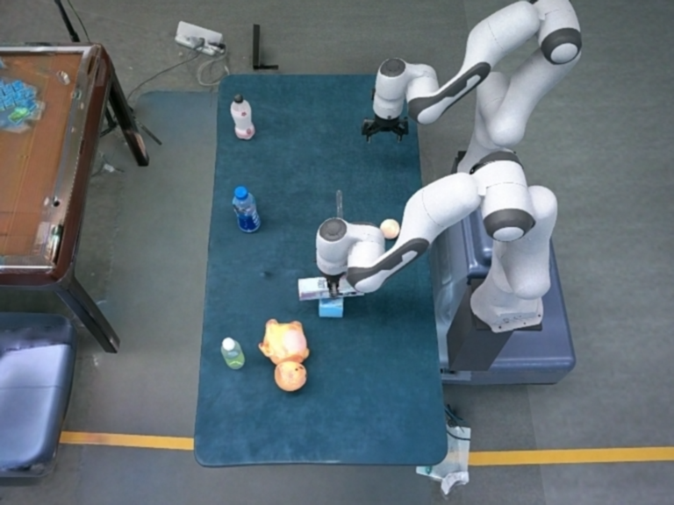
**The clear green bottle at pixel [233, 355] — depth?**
6.4 feet.

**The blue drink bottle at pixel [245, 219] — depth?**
7.2 feet.

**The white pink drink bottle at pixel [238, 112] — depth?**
7.5 feet.

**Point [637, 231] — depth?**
10.4 feet.

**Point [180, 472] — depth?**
8.6 feet.

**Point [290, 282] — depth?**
7.2 feet.

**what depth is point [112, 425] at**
8.9 feet.

